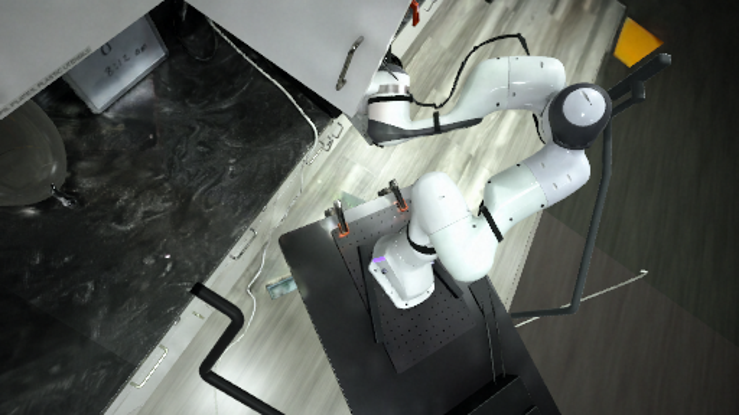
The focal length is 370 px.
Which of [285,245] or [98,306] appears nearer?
[98,306]

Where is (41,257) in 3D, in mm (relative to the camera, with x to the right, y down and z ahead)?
(-762, 116, 869)

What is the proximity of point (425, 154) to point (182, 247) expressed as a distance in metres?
1.679

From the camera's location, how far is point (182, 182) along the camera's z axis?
3.345 ft

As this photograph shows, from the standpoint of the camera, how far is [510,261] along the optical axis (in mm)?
2295

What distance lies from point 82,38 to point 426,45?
2442 mm

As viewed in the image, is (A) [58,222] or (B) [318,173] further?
(B) [318,173]

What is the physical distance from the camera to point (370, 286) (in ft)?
3.565

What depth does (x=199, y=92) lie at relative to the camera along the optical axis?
1.118 meters

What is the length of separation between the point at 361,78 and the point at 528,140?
238.5cm

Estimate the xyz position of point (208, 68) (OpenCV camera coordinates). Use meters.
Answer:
(-0.495, -0.429, 1.152)

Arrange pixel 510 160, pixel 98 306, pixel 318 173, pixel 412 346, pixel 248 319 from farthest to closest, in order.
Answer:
1. pixel 510 160
2. pixel 318 173
3. pixel 248 319
4. pixel 412 346
5. pixel 98 306

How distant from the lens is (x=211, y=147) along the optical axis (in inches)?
42.31

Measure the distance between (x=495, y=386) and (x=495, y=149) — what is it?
180.5cm

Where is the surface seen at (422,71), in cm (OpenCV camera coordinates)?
(36.3, -94.0, 257.8)

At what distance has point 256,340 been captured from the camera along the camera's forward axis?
67.99 inches

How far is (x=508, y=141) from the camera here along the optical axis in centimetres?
261.3

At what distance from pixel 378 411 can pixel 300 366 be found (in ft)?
2.723

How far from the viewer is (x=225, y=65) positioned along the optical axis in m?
1.173

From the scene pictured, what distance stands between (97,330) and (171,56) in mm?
785

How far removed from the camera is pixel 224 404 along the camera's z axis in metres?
1.610

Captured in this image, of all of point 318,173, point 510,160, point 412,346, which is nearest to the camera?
point 412,346
